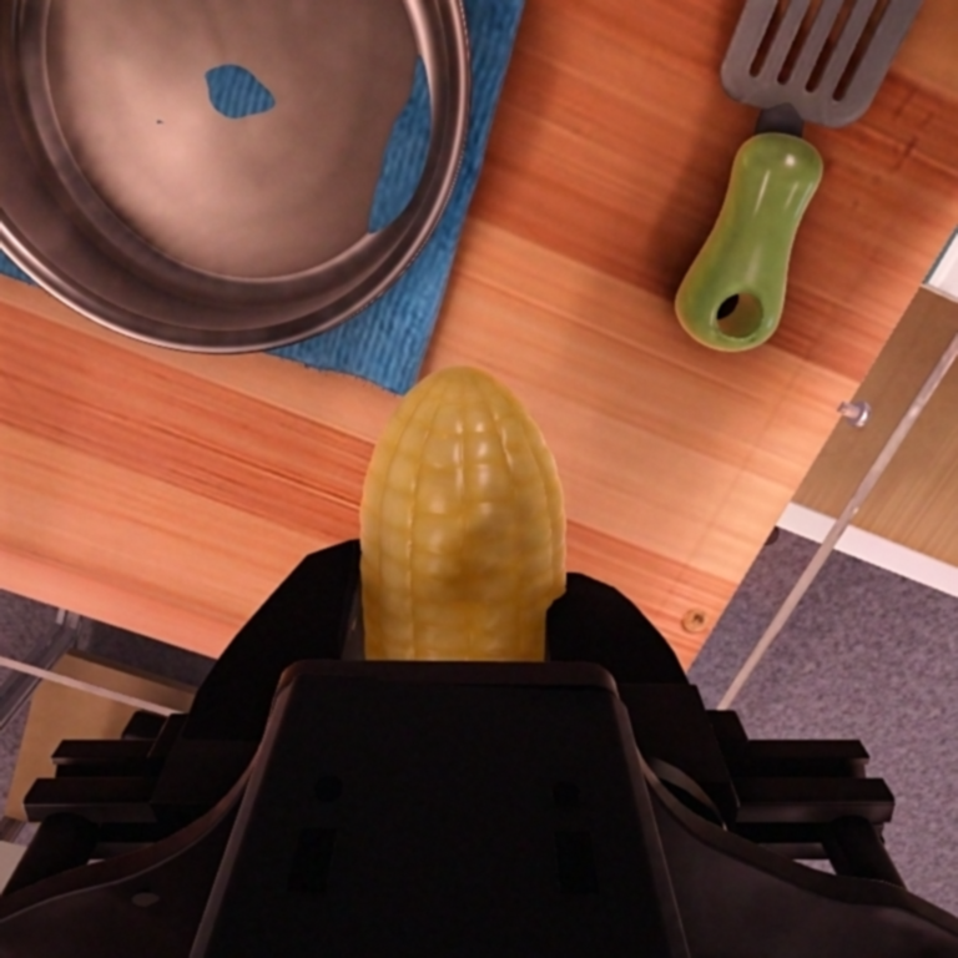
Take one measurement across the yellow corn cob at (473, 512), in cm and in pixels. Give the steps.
True size ≈ 3.0 cm
Edges: (359, 512), (565, 512)
Size in the image = 565 - 359 = 206 px
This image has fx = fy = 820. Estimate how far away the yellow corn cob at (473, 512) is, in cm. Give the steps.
Distance = focal length × true size / size in the image = 820 × 3.0 / 206 = 11.9 cm
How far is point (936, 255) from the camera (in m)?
0.188
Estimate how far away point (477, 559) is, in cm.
11.0
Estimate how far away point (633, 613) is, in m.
0.118
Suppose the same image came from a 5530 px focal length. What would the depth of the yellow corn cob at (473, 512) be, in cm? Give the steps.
Distance = focal length × true size / size in the image = 5530 × 3.0 / 206 = 80.5 cm
